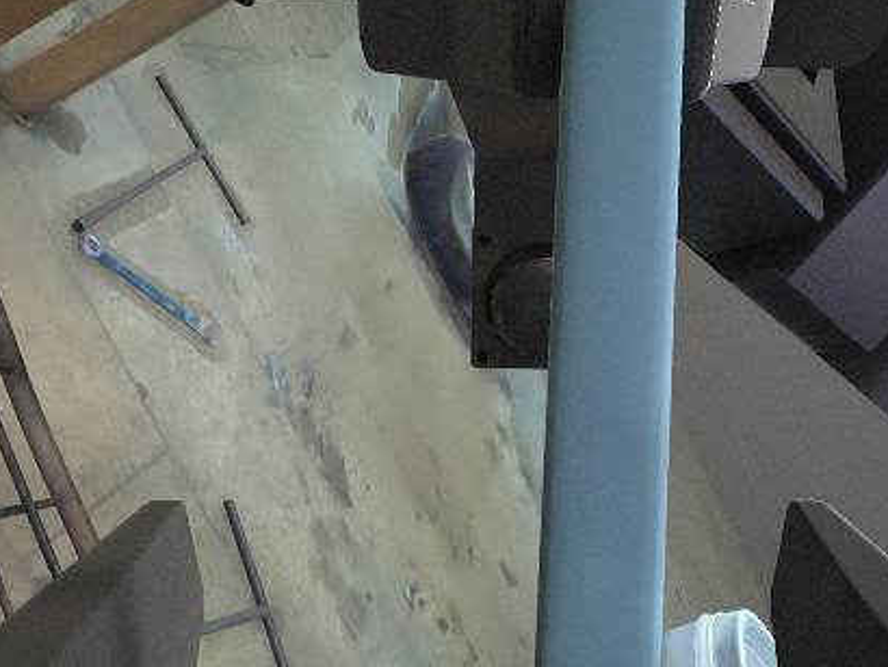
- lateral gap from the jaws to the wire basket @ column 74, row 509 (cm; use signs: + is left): 13.6
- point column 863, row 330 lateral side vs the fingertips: right
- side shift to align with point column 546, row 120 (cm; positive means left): -0.9
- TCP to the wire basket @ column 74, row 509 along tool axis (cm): 19.4
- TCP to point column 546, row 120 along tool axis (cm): 10.5
